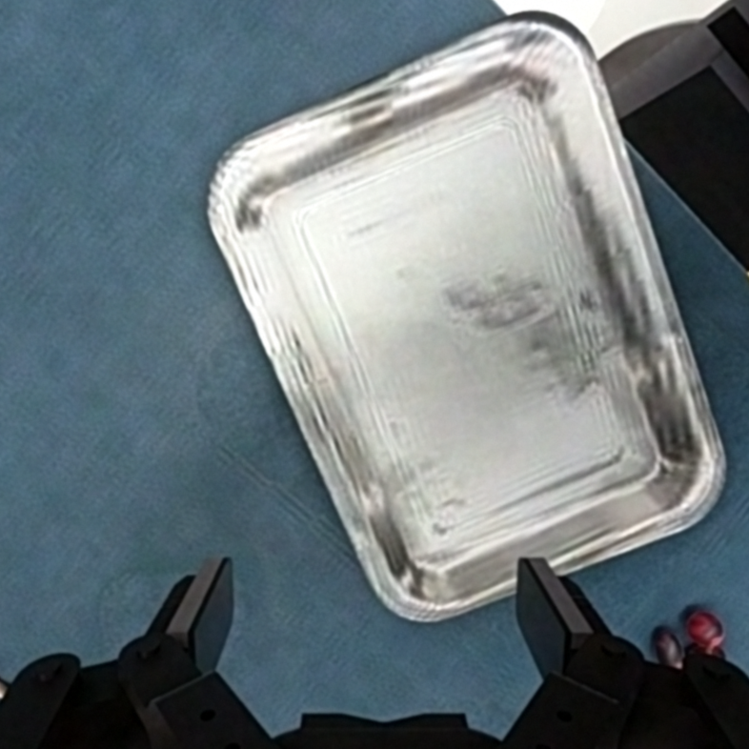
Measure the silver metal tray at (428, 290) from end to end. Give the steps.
Physical size ≈ 26.2 cm
Edges: (374, 76), (591, 563)
Size in pixels = √((591 - 374)² + (563 - 76)²) = 533 px
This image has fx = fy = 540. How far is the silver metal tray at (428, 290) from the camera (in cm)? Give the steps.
Distance = focal length × physical size / size in pixels = 540 × 26.2 / 533 = 26.5 cm
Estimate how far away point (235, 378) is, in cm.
28.6
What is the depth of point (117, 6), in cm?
25.9
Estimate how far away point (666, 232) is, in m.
0.277
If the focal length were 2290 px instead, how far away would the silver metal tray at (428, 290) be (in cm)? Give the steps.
Distance = focal length × physical size / size in pixels = 2290 × 26.2 / 533 = 112.6 cm
